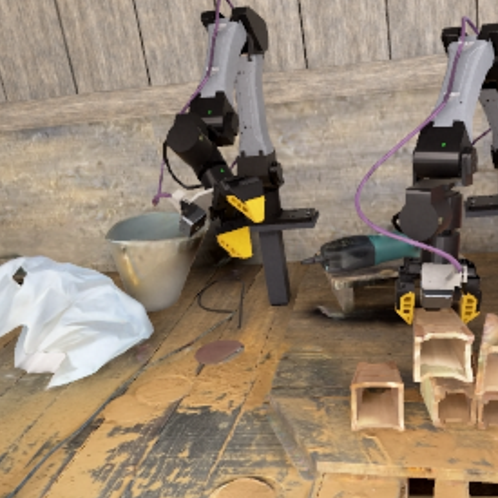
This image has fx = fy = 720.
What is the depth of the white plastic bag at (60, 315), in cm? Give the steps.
True size ≈ 24.8 cm
Opposite edges: (20, 369), (95, 270)
Size in the image = sqrt((95 - 20)^2 + (369 - 270)^2) = 124 px
Distance = focal length * true size / size in the image = 720 * 24.8 / 124 = 144.0 cm
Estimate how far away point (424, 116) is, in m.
1.73
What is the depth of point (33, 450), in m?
1.19
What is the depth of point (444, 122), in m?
1.03
